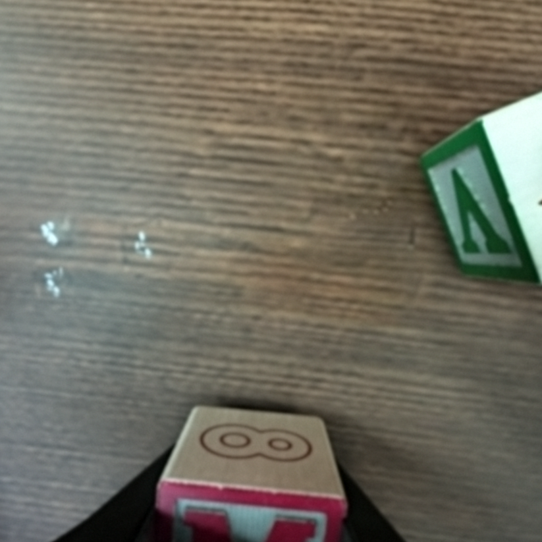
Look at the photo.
Question: How long would a straight line from the white cube at [540, 173] to the spot at [28, 212] be? Answer in cm.
Answer: Around 10.8 cm.

Question: How long would a straight line from the spot at [93, 338] to the spot at [205, 24] be? Answer in cm.
Answer: Around 8.1 cm.

Question: How long would a straight line from the spot at [426, 161] to the spot at [125, 111] be? Answer in cm.
Answer: Around 7.1 cm.

Question: How long would a straight line from the spot at [369, 404] to the spot at [452, 305] be? Answer in cm.
Answer: Around 3.1 cm.

Question: Could you estimate how far the white cube at [540, 173] is from the camera? Answer in cm.
Answer: I'd say 6.8 cm.

